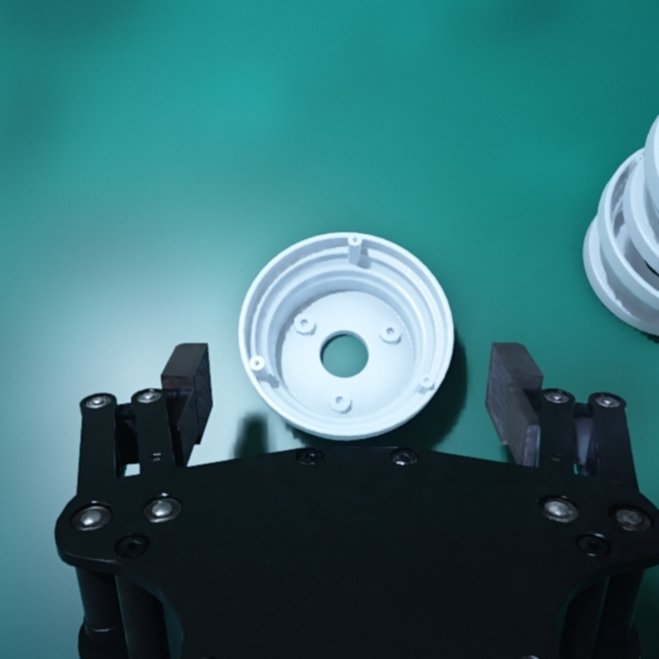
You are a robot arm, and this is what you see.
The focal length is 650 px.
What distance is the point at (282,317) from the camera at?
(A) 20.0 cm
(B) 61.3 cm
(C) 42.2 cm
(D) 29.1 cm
A
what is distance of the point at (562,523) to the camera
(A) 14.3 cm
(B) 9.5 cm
B
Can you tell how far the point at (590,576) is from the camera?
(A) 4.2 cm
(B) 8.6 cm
B
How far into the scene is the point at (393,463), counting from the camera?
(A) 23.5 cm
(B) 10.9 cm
B
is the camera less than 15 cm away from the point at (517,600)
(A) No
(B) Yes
B
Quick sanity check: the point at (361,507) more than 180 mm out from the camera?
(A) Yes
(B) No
B
